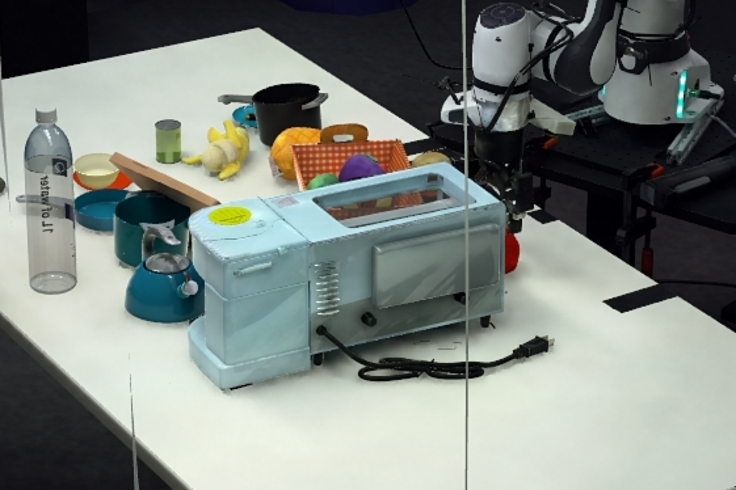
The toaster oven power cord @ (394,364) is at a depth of 4.4 m.
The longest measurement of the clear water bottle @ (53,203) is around 0.3 m.
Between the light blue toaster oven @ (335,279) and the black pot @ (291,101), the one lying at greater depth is the black pot.
